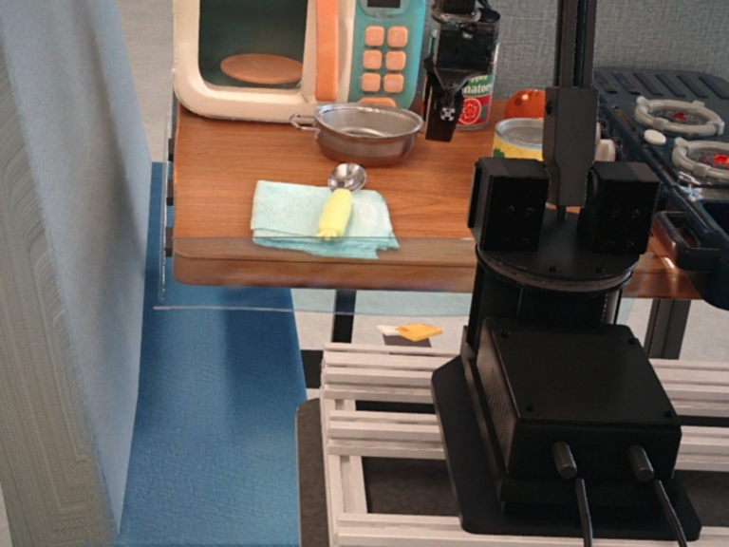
> Compute the depth of the spoon at pixel (x=327, y=225) in camera coordinates. Tell me briefly.
Depth: 1041 mm.
> Compute the depth of the silver metal container at pixel (x=346, y=140) in camera coordinates. Tell me briefly.
Depth: 1201 mm.
> Compute the depth of pixel (x=438, y=201) in camera coordinates. Tell me briefly.
Depth: 1158 mm.
> Compute the depth of pixel (x=683, y=249) in camera coordinates. Tell me briefly.
Depth: 1008 mm.
